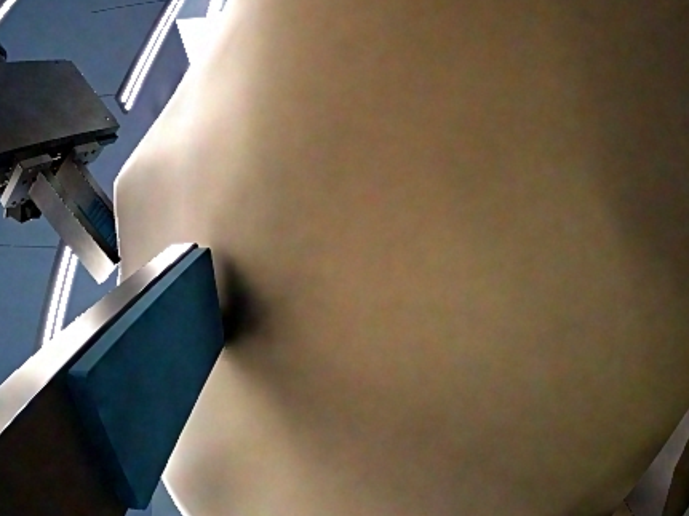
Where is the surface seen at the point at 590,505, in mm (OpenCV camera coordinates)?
(28, 27, 37)

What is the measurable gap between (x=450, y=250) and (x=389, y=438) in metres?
0.028

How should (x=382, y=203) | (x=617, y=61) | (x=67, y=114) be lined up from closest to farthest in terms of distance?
(x=617, y=61) < (x=382, y=203) < (x=67, y=114)

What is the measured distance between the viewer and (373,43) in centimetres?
4.3

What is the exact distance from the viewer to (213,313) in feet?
0.263

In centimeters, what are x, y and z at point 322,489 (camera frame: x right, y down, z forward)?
(-0.4, 4.1, 6.8)

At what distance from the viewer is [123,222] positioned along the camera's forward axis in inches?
8.57

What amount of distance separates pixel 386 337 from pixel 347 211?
1.6 cm

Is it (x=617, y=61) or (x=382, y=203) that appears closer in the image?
(x=617, y=61)

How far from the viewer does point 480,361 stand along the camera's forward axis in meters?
0.041

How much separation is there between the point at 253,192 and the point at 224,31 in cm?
4.0

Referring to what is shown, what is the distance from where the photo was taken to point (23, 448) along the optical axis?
0.028 m

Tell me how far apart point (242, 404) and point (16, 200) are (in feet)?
0.797

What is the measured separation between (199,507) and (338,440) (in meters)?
0.101

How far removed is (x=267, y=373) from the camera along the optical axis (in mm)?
72

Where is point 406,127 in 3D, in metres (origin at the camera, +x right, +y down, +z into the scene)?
(0.006, -0.013, 0.042)

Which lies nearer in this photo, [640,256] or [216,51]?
[640,256]

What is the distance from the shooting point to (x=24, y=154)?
0.204m

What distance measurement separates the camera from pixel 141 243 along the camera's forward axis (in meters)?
0.183

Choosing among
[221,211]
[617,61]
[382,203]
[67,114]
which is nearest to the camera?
[617,61]

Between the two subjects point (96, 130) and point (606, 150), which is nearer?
point (606, 150)

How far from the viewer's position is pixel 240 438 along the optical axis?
88 millimetres
